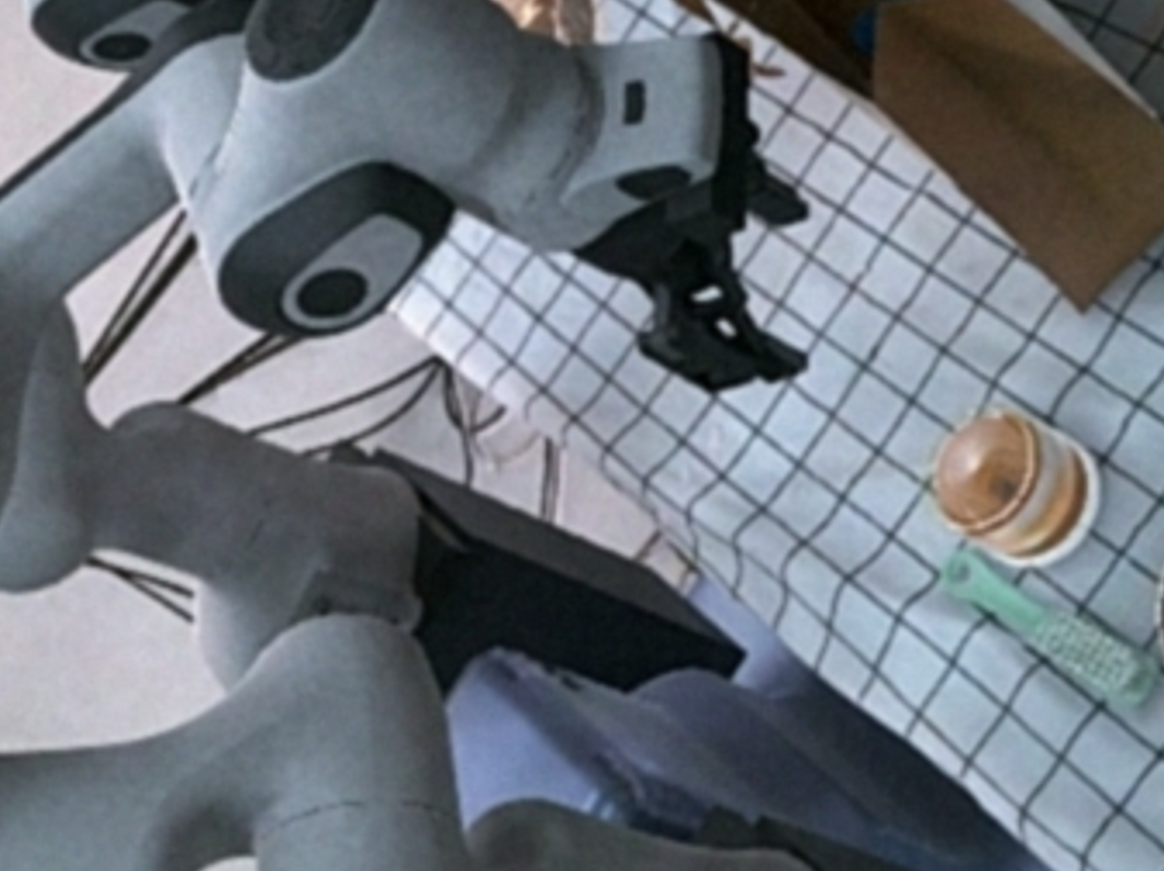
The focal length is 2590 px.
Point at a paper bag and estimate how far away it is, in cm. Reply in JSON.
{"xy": [1089, 160], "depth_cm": 152.5}
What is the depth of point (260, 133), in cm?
109.6
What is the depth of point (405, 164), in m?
1.10
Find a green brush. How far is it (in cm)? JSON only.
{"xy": [1124, 679], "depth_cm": 144.4}
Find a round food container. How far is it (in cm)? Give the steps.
Location: (968, 461)
Opposite edges: (933, 440), (1077, 523)
Apparent span = sqrt((1077 - 933)^2 + (523 - 440)^2) = 166 px
Real span: about 9.4 cm
Depth = focal length * real span / apparent span = 2590 * 9.4 / 166 = 146.7 cm
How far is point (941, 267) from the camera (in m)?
1.66
